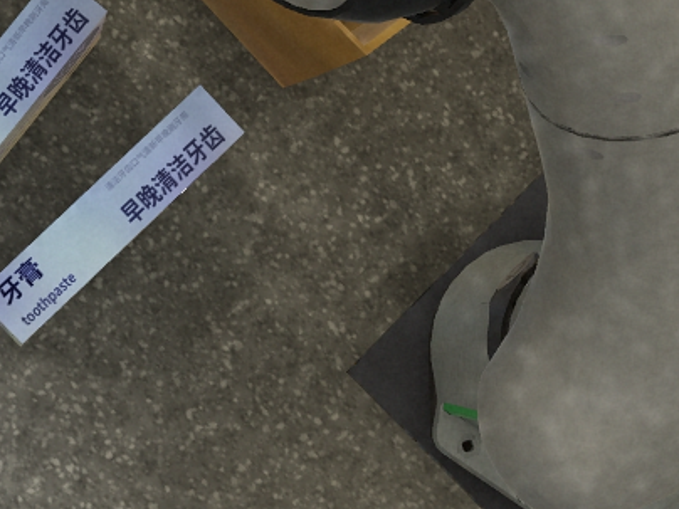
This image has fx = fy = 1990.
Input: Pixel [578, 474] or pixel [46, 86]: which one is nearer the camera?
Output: Pixel [578, 474].
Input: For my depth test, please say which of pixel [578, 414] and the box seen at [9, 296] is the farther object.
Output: The box seen at [9, 296].
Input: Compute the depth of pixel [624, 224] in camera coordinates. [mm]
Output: 868mm.
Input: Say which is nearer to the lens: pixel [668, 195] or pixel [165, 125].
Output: Pixel [668, 195].
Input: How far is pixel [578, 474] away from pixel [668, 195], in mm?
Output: 157mm.
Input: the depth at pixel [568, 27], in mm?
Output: 795mm.
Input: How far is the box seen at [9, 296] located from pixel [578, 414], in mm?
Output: 641mm.
